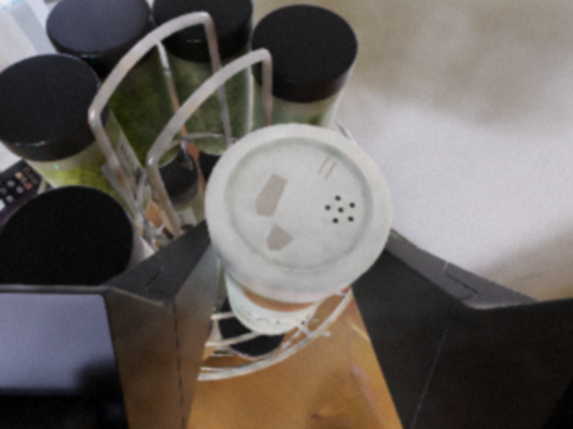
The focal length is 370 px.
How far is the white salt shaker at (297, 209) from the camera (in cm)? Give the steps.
Actual span: about 4.2 cm
Edges: (223, 268), (367, 154)
Apparent span = sqrt((367 - 223)^2 + (268 - 154)^2) = 184 px
Depth = focal length * actual span / apparent span = 370 * 4.2 / 184 = 8.4 cm
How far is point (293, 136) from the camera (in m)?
0.087
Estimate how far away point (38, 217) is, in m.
0.122
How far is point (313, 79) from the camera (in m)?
0.144
